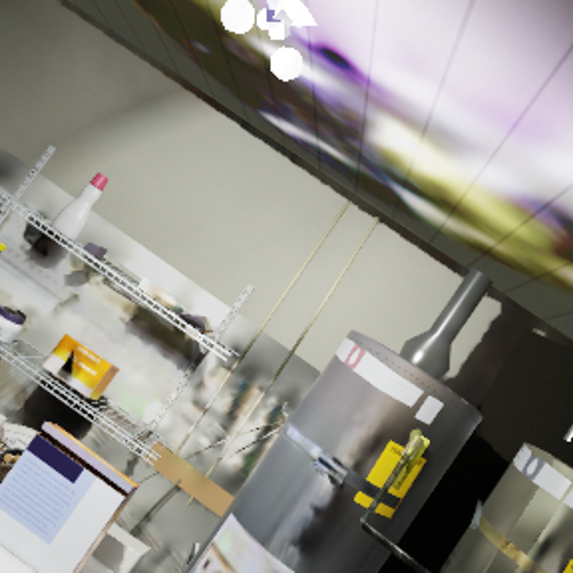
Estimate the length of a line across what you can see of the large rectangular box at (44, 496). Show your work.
Real size ≈ 28.9 cm
Opposite edges: (9, 471), (103, 539)
Apparent size = √((103 - 9)² + (539 - 471)²) = 116 px
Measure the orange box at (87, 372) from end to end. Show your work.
Real size ≈ 20.1 cm
Opposite edges: (53, 349), (107, 387)
Apparent size = √((107 - 53)² + (387 - 349)²) = 66 px
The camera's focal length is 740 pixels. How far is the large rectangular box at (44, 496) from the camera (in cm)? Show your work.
Depth = focal length · real size / apparent size = 740 · 28.9 / 116 = 184.4 cm
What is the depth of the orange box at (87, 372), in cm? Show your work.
Depth = focal length · real size / apparent size = 740 · 20.1 / 66 = 225.4 cm
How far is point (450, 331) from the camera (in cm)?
222.1
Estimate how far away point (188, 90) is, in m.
2.631
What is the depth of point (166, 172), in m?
2.606
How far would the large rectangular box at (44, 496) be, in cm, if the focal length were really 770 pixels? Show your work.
Depth = focal length · real size / apparent size = 770 · 28.9 / 116 = 191.8 cm
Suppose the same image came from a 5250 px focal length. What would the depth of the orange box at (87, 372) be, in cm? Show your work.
Depth = focal length · real size / apparent size = 5250 · 20.1 / 66 = 1598.9 cm
